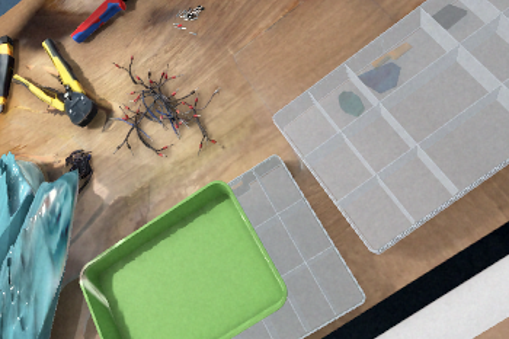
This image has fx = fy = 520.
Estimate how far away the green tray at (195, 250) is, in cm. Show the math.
True size ~ 24.3 cm
Edge pixels: (98, 335), (258, 237)
Size in the image = sqrt((258 - 98)**2 + (335 - 237)**2) = 188 px
Depth = focal length * true size / size in the image = 520 * 24.3 / 188 = 67.2 cm
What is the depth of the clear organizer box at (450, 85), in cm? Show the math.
True size ~ 22.4 cm
Edge pixels: (401, 19), (508, 163)
Size in the image = sqrt((508 - 401)**2 + (163 - 19)**2) = 179 px
Depth = focal length * true size / size in the image = 520 * 22.4 / 179 = 65.1 cm
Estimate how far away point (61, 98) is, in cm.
89.1
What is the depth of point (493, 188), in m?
0.641
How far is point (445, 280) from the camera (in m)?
1.295
